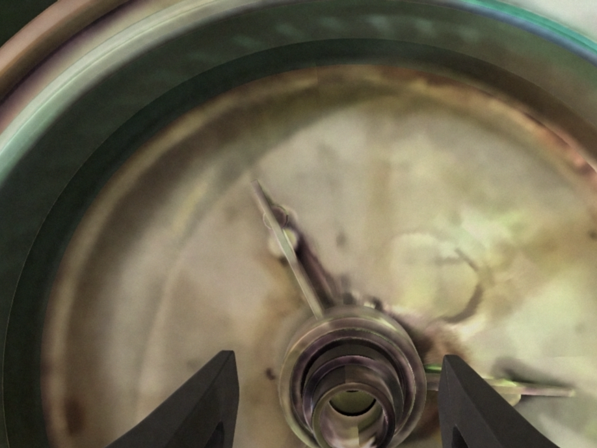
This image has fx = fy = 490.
Question: What left-right shift would put the TCP in line with the spot at pixel 36,59?
Answer: left: 5.6 centimeters

Question: The spot at pixel 186,135 left of the gripper? Return a boolean.
Answer: true

Question: From the tips of the fingers, how far is it to the spot at pixel 235,44?
Answer: 7.4 centimeters

Question: Along the approach axis only, how far from the fingertips to the spot at pixel 186,135?
Answer: 4.1 centimeters

